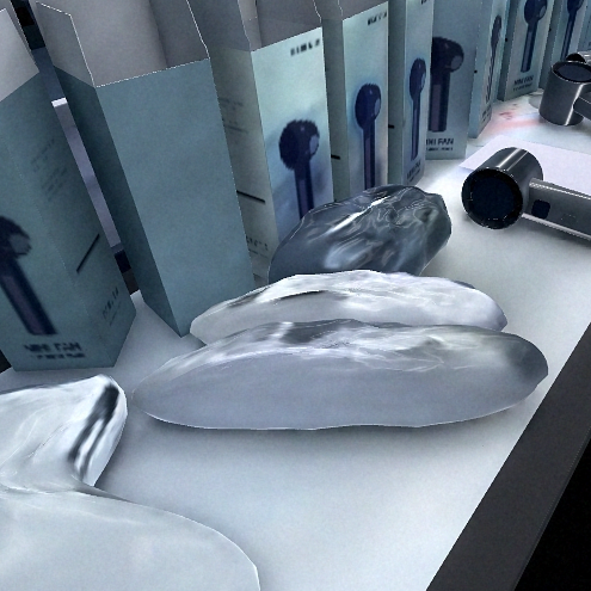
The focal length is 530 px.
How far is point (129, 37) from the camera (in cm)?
33.1
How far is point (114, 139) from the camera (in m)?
0.296
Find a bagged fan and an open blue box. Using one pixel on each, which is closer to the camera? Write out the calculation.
Bagged fan: pixel (295, 393), depth ≈ 29.4 cm
Open blue box: pixel (167, 203), depth ≈ 33.7 cm
Comparison: 29.4 < 33.7
Closer to the camera: bagged fan
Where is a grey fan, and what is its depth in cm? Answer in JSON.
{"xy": [573, 211], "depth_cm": 45.7}
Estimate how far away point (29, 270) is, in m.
0.318
